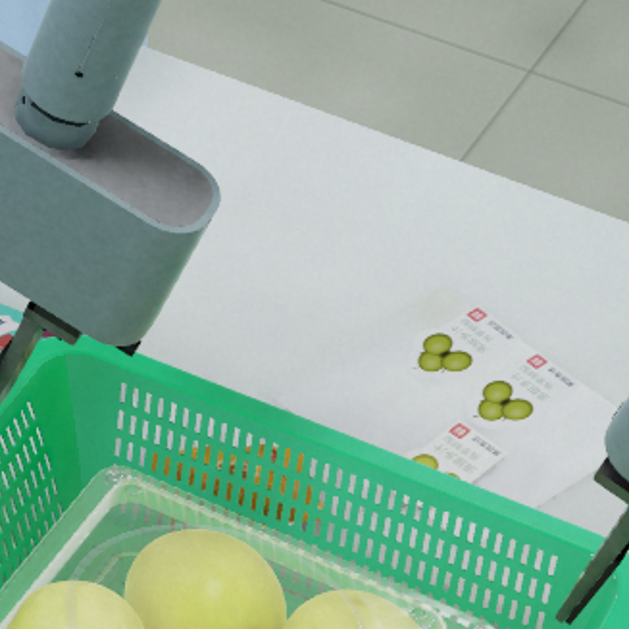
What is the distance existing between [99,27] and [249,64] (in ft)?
6.188

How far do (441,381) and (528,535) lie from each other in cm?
23.1

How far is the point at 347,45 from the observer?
2929 mm

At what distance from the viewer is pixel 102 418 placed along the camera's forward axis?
1.321 m

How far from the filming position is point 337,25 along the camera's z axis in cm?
295.6

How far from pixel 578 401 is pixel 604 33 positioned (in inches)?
62.40

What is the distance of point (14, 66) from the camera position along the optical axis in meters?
1.091

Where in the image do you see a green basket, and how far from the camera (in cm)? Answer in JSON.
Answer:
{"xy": [77, 452], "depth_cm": 133.3}

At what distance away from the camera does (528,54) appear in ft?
9.631

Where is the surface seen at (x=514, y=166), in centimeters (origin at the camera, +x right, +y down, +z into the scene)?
(22.1, -16.4, 278.2)

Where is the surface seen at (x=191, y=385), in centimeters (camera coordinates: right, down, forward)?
(-6.3, 3.6, 129.0)

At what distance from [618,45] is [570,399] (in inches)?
61.72

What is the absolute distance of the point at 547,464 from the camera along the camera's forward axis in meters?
1.410

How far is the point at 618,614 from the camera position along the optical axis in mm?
1194

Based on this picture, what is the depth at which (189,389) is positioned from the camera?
128.8 centimetres
